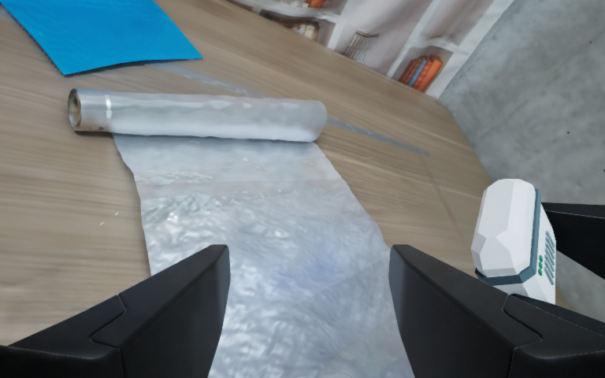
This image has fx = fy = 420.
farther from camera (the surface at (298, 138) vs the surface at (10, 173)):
the surface at (298, 138)
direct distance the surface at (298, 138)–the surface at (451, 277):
532 mm
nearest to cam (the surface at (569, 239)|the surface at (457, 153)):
the surface at (569, 239)
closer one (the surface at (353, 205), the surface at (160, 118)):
the surface at (160, 118)
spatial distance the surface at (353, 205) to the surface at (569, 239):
338 mm
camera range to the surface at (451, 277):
78 mm
